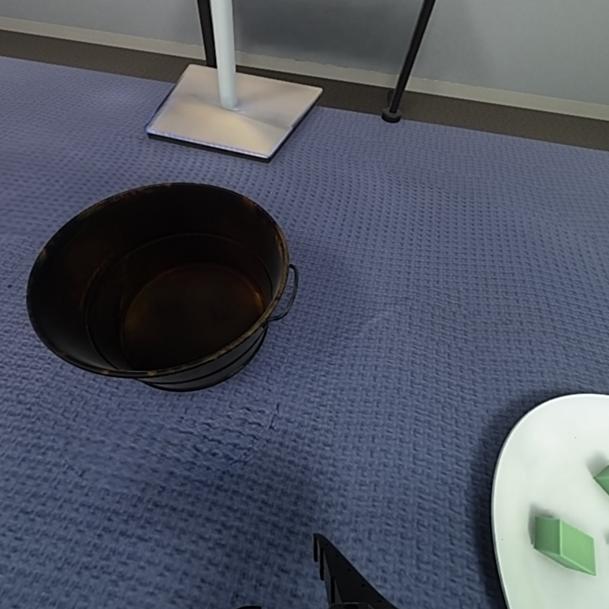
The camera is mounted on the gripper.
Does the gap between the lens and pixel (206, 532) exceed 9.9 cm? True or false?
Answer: true
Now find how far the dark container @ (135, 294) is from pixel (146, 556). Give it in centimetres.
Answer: Somewhere around 20.8 cm.
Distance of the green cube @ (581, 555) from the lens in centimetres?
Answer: About 18.4 cm.
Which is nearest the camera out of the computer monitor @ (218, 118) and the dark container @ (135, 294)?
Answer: the dark container
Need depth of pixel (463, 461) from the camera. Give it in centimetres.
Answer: The camera is 22.5 cm from pixel (463, 461).
